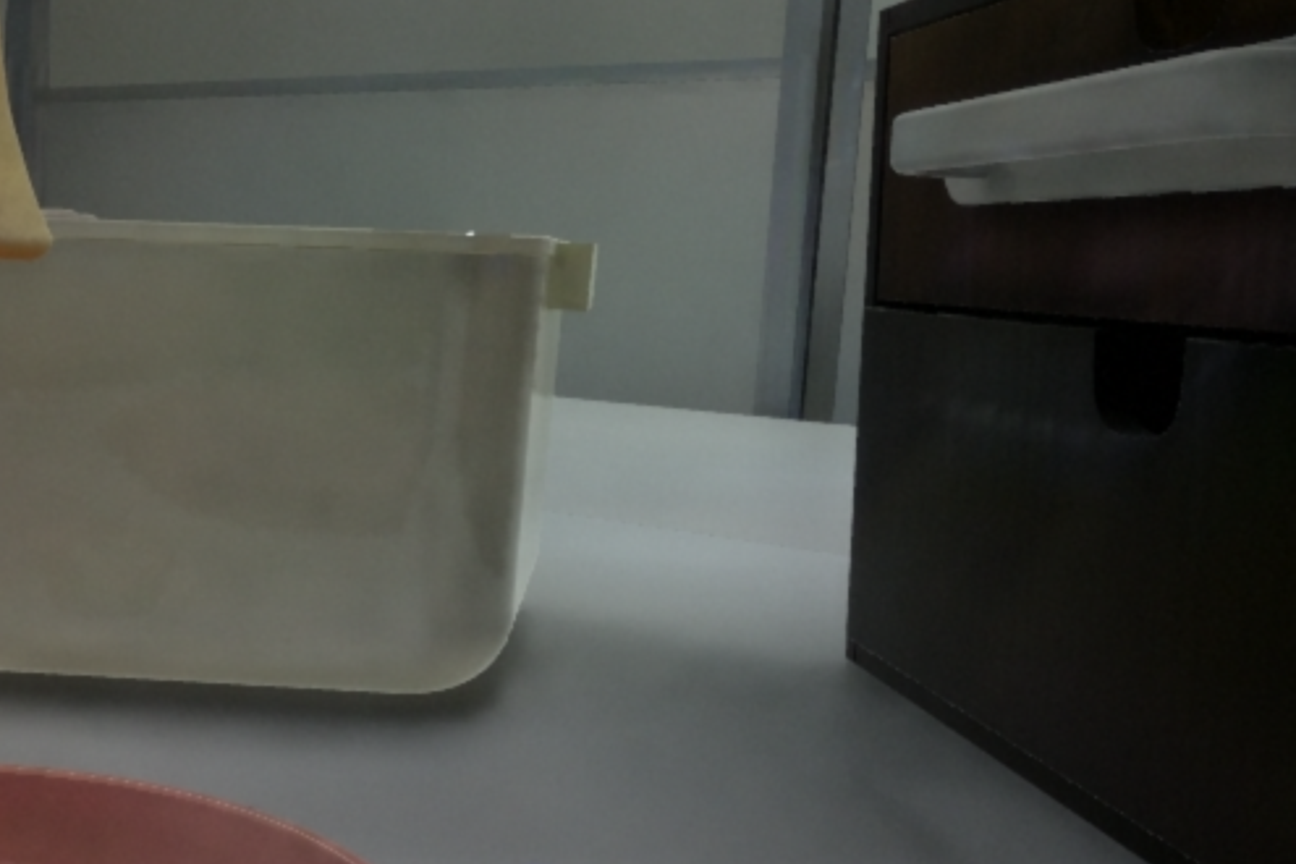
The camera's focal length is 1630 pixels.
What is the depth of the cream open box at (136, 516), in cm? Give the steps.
Actual size ≈ 12.7 cm
Opposite edges: (131, 677), (147, 220)
Apparent size = √((147 − 131)² + (677 − 220)²) = 457 px
Depth = focal length × actual size ÷ apparent size = 1630 × 12.7 ÷ 457 = 45.3 cm
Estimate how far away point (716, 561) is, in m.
0.701
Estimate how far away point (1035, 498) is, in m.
0.399
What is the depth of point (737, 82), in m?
1.431
